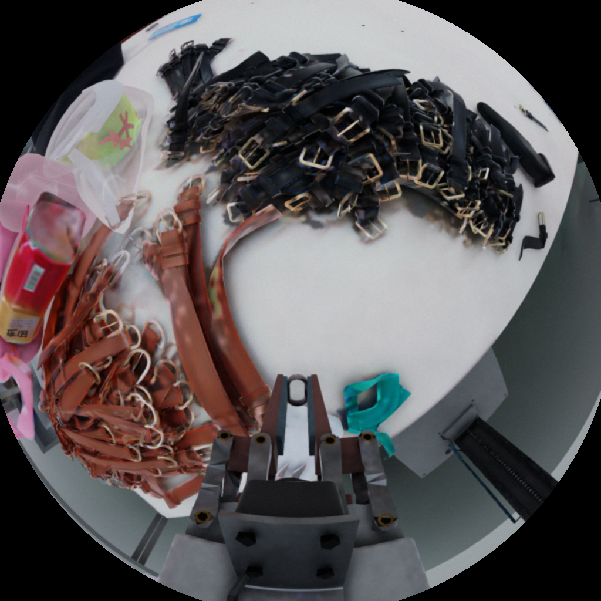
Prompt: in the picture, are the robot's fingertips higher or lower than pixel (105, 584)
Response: In the picture, the robot's fingertips appear higher than pixel (105, 584).

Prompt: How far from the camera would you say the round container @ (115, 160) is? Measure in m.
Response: The camera is 0.121 m from the round container @ (115, 160).

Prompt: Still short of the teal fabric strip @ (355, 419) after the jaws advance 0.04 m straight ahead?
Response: no

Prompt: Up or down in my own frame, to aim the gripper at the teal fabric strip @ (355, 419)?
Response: For pointing at the teal fabric strip @ (355, 419), the required vertical shift in the end effector's frame is down.

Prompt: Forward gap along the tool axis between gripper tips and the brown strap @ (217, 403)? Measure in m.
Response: Around 0.010 m forward.

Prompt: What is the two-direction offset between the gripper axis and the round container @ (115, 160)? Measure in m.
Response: To center the round container @ (115, 160) on the tool axis, the gripper moves 0.173 m left and 0.200 m up.

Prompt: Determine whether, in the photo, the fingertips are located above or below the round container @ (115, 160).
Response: In the photo, the fingertips are below the round container @ (115, 160).

